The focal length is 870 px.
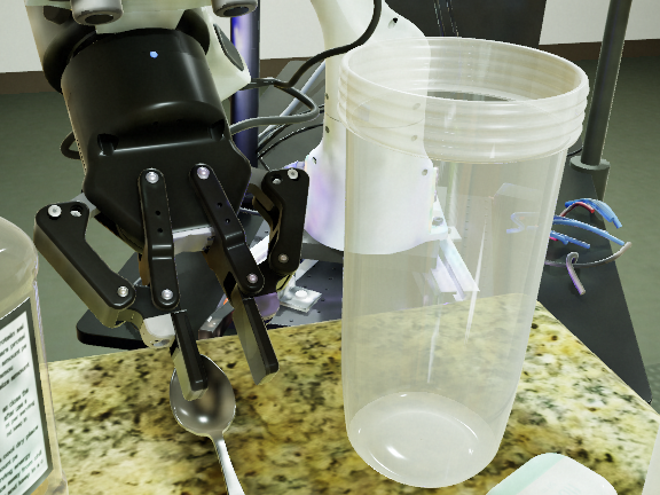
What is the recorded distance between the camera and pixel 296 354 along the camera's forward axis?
1.630ft

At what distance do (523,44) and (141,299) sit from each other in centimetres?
127.7

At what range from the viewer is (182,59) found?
42.0 cm

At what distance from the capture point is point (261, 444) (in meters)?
0.426

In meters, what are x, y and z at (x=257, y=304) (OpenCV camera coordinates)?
(-0.034, 0.027, 0.407)

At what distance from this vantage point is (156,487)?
0.397 meters

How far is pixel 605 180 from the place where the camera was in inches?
55.25

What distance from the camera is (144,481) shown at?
0.400 metres

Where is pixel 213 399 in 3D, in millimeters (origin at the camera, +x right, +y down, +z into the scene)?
(-60, 78, 447)

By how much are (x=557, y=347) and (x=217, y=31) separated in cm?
26.9

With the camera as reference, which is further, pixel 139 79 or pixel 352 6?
pixel 352 6

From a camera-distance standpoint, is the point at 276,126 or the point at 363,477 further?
the point at 276,126

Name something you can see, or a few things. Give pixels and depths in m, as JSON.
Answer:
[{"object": "clear tall cup", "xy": [462, 185], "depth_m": 0.319}]

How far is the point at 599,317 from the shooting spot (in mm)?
990

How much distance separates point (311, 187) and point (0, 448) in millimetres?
680

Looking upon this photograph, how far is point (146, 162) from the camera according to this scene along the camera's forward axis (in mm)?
417

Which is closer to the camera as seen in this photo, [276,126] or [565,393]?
[565,393]

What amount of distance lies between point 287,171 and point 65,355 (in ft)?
6.137
